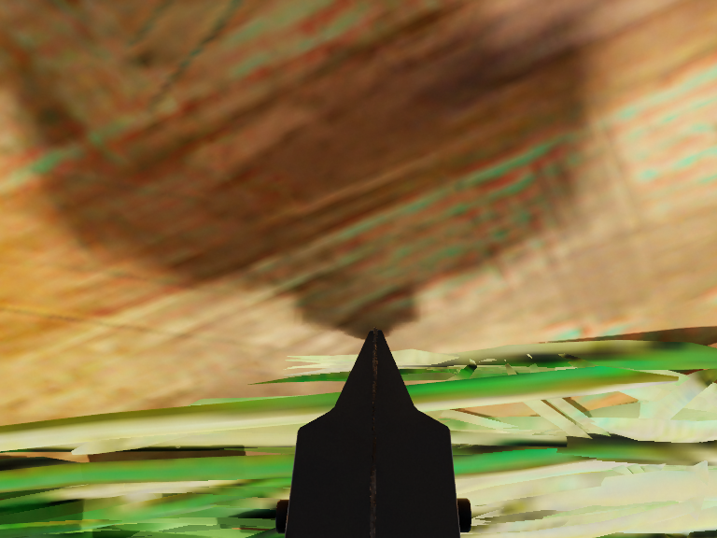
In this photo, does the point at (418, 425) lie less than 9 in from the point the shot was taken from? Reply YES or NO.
YES

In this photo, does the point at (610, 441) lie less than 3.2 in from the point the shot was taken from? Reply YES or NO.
NO

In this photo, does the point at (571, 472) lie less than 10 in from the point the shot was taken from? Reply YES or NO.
YES

